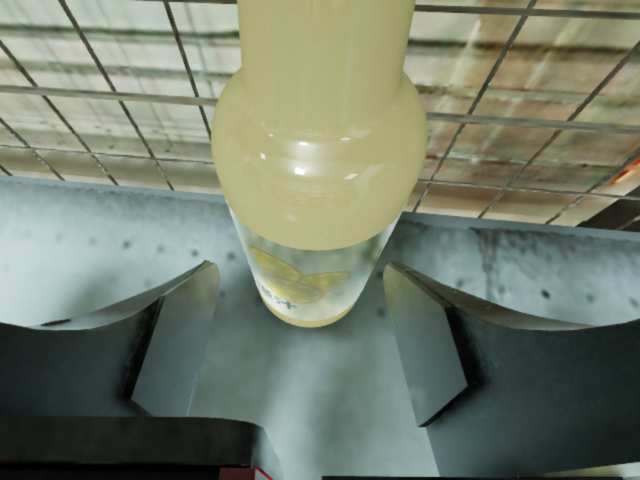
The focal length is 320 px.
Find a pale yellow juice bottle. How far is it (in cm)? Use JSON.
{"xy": [328, 122], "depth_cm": 6.8}
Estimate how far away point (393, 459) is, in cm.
15.8
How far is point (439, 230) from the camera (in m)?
0.219
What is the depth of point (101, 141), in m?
0.320
